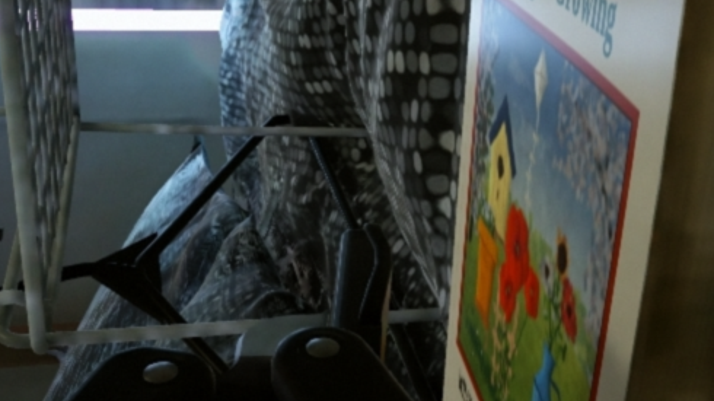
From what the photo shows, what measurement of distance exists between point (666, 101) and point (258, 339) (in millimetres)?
65

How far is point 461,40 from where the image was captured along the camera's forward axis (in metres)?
0.350

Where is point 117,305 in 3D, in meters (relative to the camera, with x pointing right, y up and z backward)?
(-0.238, -0.105, -1.006)

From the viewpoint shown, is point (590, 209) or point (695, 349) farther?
point (590, 209)

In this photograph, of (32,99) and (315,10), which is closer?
(32,99)

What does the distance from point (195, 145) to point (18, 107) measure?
1068 mm

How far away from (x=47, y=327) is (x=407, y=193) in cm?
15.3

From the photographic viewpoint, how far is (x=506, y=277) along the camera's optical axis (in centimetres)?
23.4

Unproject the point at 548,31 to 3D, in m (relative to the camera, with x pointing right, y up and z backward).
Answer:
(0.038, 0.034, -0.198)

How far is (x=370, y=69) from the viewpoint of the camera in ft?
1.491

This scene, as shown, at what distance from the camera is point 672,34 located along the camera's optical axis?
0.136 metres

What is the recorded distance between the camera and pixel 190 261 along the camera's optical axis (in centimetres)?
83.7

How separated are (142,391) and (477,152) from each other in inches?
6.43

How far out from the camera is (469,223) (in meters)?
0.270

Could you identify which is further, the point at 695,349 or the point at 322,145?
the point at 322,145

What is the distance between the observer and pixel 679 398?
15.7cm

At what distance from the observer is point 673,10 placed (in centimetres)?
13.6
